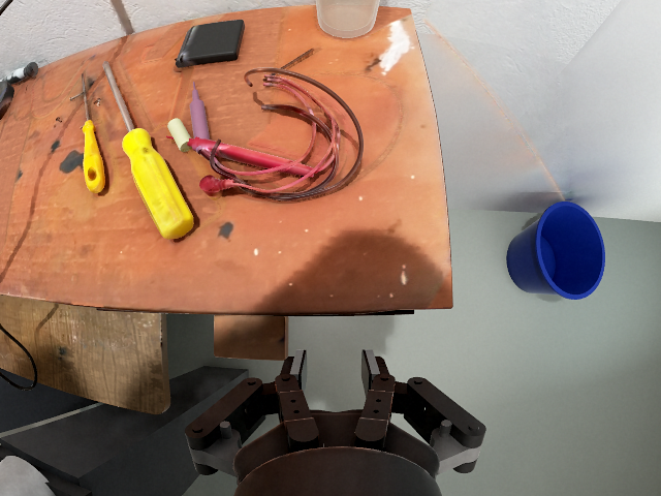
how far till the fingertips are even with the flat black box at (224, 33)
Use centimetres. 8.2 cm.
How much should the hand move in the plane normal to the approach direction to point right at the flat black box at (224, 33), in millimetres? 103 mm to the left; 274 mm up.
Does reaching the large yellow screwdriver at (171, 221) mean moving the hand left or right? Left.
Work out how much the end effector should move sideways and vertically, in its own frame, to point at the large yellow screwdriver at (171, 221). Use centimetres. 11.0 cm to the left; 9.7 cm up.
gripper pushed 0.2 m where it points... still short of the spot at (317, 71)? No.
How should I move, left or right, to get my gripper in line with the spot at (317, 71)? Left.
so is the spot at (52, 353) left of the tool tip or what Yes.
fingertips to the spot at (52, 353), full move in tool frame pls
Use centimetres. 41.6 cm to the left; 9.6 cm down; 12.5 cm forward.
